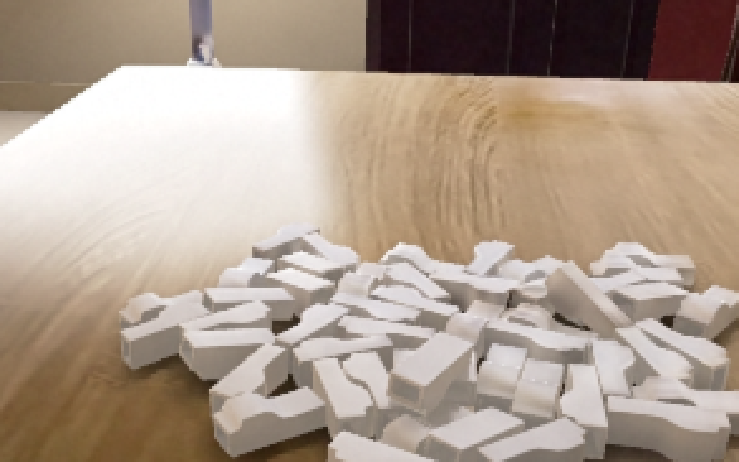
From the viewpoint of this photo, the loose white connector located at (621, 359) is 247 mm away.
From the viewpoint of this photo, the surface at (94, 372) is 251 mm away.
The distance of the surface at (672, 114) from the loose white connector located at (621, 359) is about 280 mm.
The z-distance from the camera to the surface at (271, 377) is 242 mm.
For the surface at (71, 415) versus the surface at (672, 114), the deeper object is the surface at (672, 114).
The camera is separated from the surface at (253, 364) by 238 mm.
